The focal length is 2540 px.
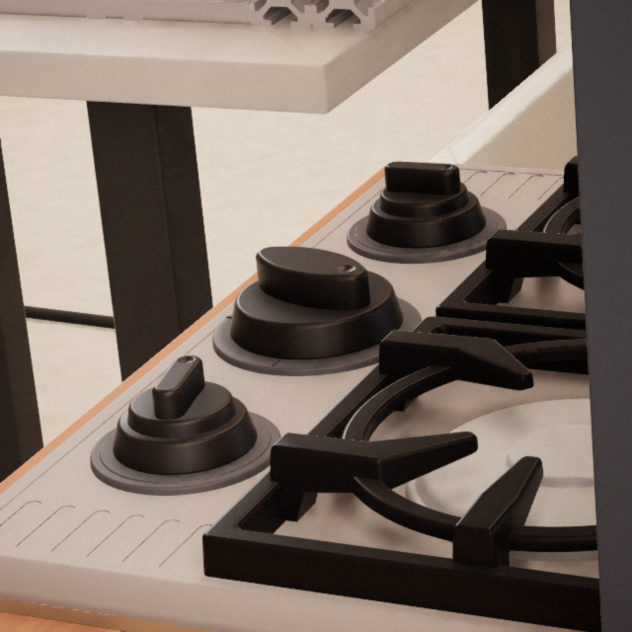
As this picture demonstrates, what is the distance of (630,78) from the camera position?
0.460 m

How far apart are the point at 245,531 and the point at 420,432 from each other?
81mm

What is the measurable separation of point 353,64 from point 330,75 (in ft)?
0.075

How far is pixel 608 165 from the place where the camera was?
468mm

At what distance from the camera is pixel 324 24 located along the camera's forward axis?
3.603ft

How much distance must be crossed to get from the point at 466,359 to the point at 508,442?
0.101ft

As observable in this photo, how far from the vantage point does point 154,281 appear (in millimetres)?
1145

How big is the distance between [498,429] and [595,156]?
0.565 feet

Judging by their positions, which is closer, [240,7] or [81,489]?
[81,489]

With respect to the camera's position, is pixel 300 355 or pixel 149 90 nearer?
pixel 300 355

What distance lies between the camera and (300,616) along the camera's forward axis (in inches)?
22.39

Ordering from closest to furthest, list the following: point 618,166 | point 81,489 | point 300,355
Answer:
point 618,166, point 81,489, point 300,355

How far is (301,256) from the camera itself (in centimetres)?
70.9

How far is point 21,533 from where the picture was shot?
0.614m

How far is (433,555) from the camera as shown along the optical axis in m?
0.585

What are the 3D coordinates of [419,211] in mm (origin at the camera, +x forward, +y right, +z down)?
(763, 31, -31)

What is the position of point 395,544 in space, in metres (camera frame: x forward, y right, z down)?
(0.591, 0.018, 0.053)
